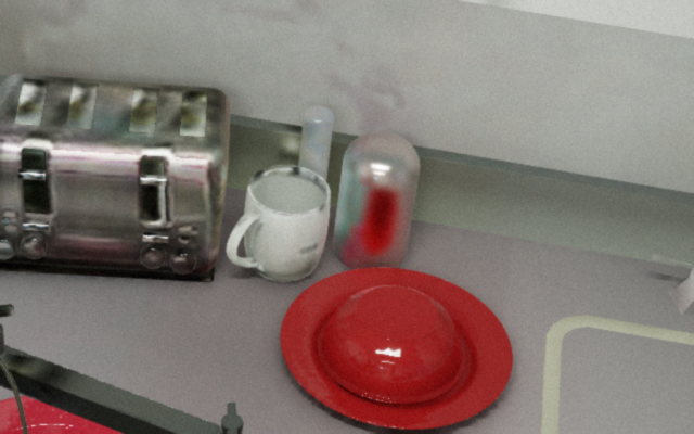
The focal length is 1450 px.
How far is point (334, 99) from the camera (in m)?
1.76
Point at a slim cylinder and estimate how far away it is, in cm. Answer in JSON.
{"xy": [318, 114], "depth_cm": 168.7}
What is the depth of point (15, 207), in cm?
161.5
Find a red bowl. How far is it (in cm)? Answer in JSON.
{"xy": [376, 344], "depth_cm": 155.2}
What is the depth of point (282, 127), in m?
1.79
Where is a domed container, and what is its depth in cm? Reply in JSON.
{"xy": [364, 188], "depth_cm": 166.3}
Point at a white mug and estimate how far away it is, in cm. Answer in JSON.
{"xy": [287, 239], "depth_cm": 164.8}
